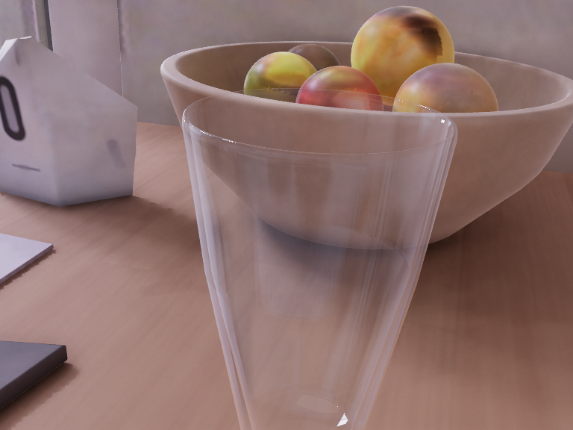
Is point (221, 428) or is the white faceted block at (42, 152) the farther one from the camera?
Farther: the white faceted block at (42, 152)
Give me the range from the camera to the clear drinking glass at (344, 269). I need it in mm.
Maybe 139 mm.
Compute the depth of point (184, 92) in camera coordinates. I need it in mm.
371 mm or so.
